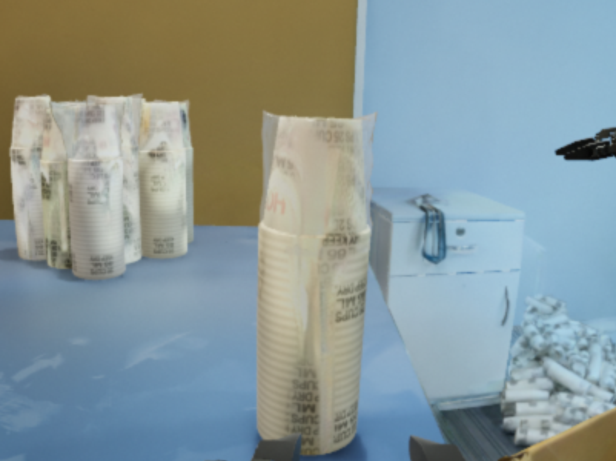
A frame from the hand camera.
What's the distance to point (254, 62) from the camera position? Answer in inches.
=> 64.7 in.
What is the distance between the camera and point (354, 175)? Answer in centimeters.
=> 27.0 cm.
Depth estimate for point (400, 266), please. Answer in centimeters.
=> 184.4 cm.
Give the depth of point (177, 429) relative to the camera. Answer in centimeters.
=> 31.0 cm.
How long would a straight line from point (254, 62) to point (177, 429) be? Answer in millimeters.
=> 1464 mm.
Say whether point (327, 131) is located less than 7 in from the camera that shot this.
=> Nope.
